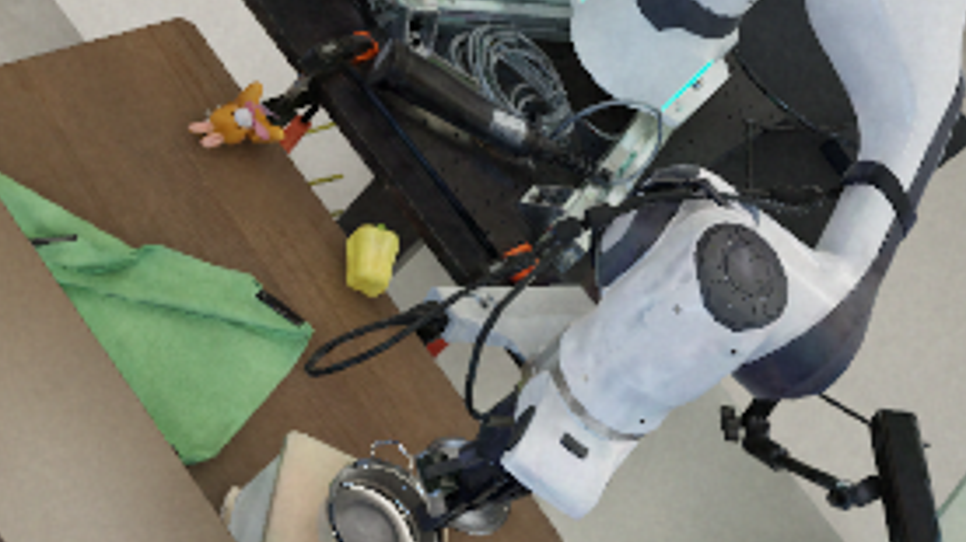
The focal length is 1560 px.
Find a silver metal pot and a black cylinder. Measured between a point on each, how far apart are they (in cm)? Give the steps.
Silver metal pot: at (383, 519), depth: about 118.1 cm
Black cylinder: at (526, 138), depth: about 153.9 cm
Gap in the image plane: about 37.3 cm
Depth gap = 153.9 - 118.1 = 35.8 cm
Distance = sqrt(gap in the image plane^2 + depth gap^2) = sqrt(37.3^2 + 35.8^2) = 51.7 cm
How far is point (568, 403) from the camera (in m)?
0.989
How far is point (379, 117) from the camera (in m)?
1.531
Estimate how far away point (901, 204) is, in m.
1.024
